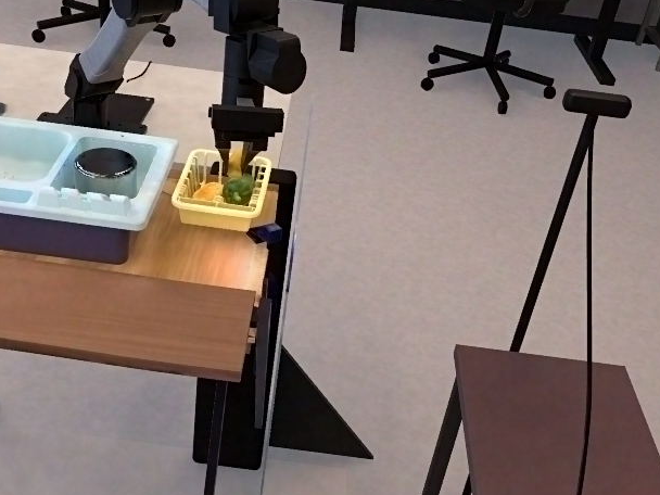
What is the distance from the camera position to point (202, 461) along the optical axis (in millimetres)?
1827

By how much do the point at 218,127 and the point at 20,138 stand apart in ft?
1.365

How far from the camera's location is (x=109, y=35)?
4.427 feet

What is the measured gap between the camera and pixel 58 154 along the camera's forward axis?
1308mm

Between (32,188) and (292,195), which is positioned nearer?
(32,188)

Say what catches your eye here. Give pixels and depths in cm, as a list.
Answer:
- yellow dish rack [190,205]: 121.0 cm

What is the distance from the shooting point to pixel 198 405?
1.739m

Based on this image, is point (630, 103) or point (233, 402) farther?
point (233, 402)

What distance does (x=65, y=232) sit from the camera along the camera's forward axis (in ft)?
3.678

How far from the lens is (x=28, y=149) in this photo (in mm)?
1305

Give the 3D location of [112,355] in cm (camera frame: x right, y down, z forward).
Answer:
(-23.2, 11.5, 89.0)

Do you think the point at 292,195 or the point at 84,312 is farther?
the point at 292,195

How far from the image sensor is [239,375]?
89.6 centimetres

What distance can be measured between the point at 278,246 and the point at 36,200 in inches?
19.90

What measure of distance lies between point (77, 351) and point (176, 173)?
1.904 feet

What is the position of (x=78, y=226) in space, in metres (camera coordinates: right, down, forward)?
(-0.335, -0.028, 1.114)

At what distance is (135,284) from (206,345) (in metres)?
0.138

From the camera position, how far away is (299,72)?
1078 millimetres
